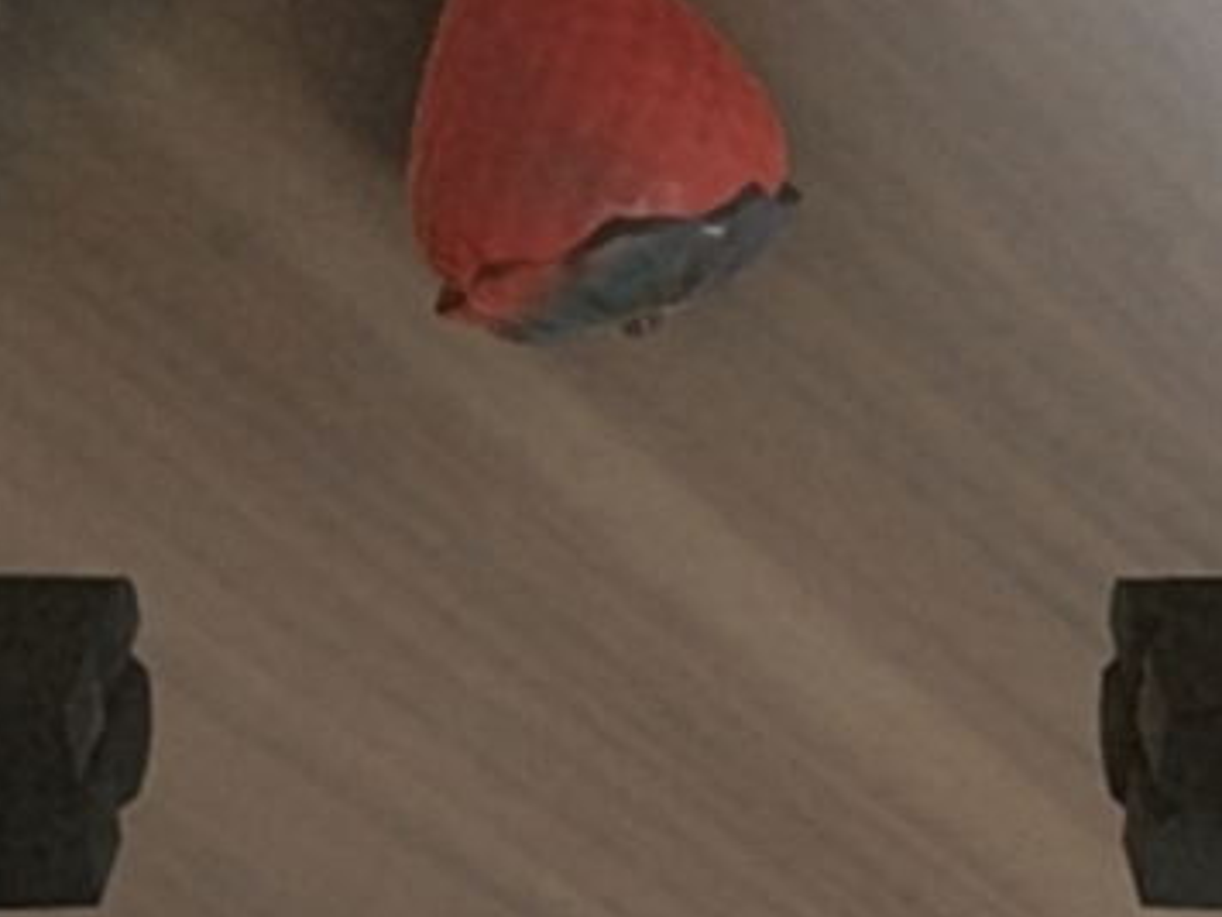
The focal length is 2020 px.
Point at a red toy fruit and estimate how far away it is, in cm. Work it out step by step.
Location: (550, 73)
Edges: (422, 86), (798, 205)
Apparent size = sqrt((798 - 422)**2 + (205 - 86)**2) = 394 px
True size ~ 4.3 cm
Distance from the camera = focal length * true size / apparent size = 2020 * 4.3 / 394 = 22.0 cm
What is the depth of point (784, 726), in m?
0.29
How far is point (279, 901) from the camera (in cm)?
30.7
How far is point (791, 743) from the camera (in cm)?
29.4
